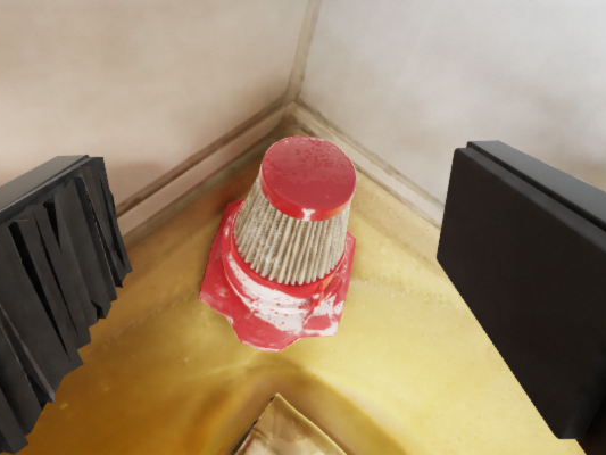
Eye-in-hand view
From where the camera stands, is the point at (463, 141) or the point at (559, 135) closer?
the point at (559, 135)
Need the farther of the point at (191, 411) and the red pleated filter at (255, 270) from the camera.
It's the point at (191, 411).
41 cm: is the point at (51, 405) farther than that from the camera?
No.
